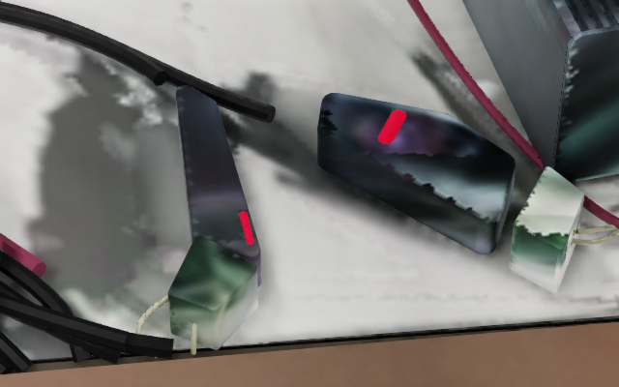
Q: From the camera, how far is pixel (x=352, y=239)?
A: 589 mm
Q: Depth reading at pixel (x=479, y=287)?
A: 576 mm
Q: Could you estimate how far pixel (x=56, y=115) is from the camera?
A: 627 mm
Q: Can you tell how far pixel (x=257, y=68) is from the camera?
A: 643 mm
